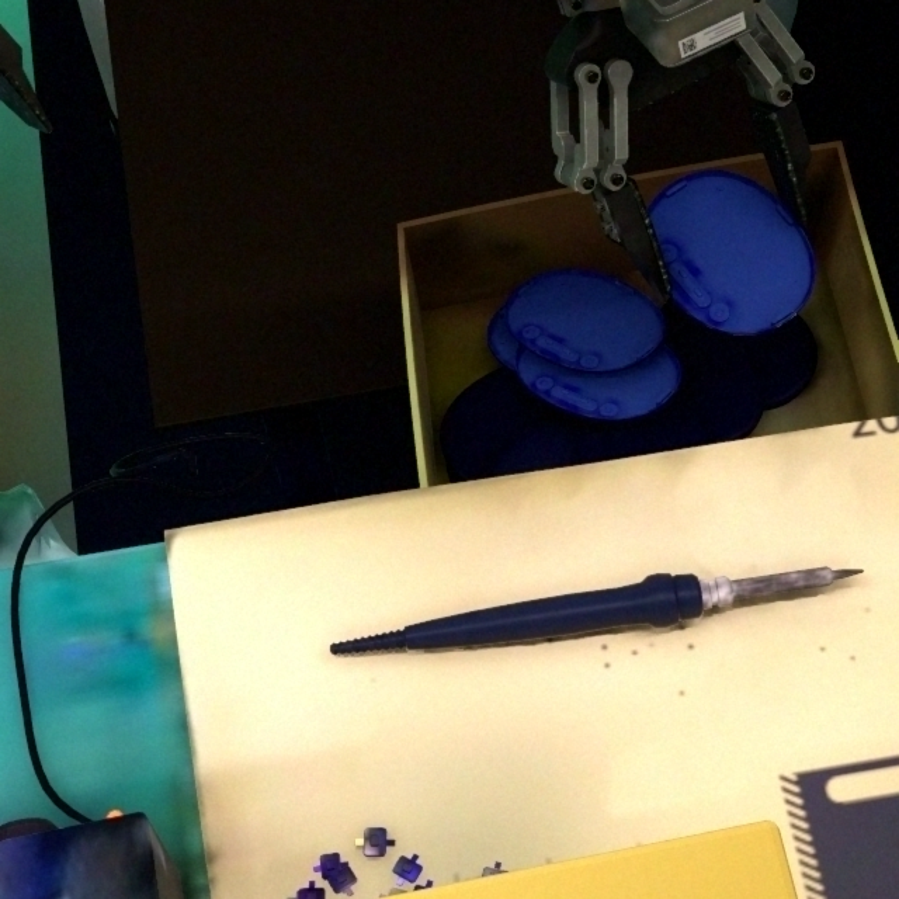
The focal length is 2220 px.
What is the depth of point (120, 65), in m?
1.41
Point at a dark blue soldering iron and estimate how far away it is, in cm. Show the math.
Position in the image: (646, 596)
Edge pixels: (339, 640), (849, 577)
Size in the image = sqrt((849 - 339)^2 + (640 - 577)^2) = 514 px
Physical size: about 20.9 cm
Distance = focal length * physical size / size in the image = 2220 * 20.9 / 514 = 90.3 cm
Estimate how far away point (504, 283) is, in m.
1.10
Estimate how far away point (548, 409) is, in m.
1.06
